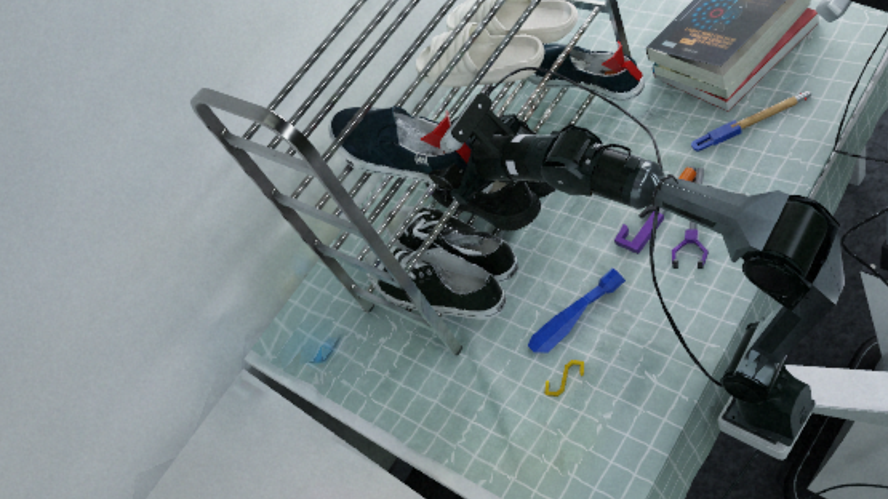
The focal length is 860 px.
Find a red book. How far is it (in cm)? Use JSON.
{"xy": [748, 83], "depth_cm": 157.2}
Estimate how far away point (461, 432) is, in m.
1.412
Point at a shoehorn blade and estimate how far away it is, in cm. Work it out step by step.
Location: (541, 336)
Opposite edges: (533, 350), (618, 272)
Apparent span = sqrt((618 - 533)**2 + (350 - 272)**2) = 115 px
Real span ~ 19.3 cm
Distance from the camera = focal length * real span / apparent span = 860 * 19.3 / 115 = 144.3 cm
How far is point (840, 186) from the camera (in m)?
1.546
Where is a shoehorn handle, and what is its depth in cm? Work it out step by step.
Location: (733, 125)
Opposite edges: (692, 147), (810, 93)
Apparent span = sqrt((810 - 692)**2 + (147 - 93)**2) = 130 px
Real span ~ 22.0 cm
Distance from the camera = focal length * real span / apparent span = 860 * 22.0 / 130 = 145.5 cm
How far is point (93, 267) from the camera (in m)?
1.370
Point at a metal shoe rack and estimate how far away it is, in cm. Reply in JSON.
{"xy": [213, 123], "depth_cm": 122.7}
